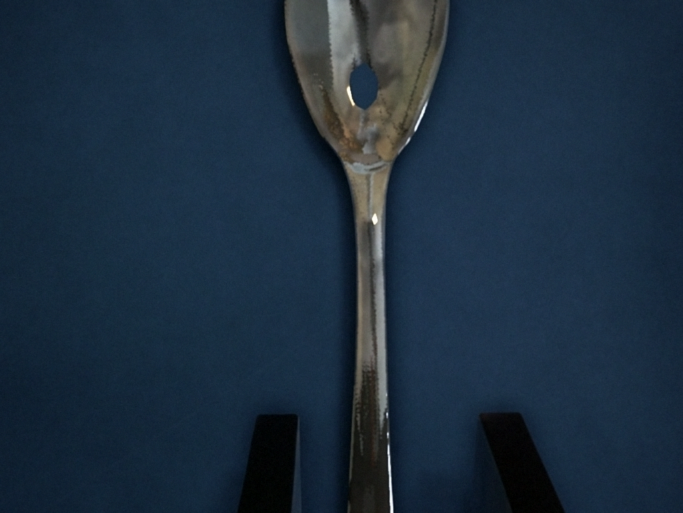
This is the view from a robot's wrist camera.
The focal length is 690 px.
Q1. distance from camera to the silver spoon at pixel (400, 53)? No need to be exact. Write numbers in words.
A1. Fifteen centimetres.

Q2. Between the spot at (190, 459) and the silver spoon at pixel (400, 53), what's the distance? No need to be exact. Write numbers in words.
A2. Nine centimetres.

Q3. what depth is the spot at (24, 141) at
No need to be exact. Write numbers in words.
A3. Fourteen centimetres.

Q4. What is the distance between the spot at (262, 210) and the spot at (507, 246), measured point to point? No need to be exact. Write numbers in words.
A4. Five centimetres.

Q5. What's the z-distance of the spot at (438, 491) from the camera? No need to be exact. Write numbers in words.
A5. Thirteen centimetres.

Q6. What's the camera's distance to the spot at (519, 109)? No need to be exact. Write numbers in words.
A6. Fifteen centimetres.

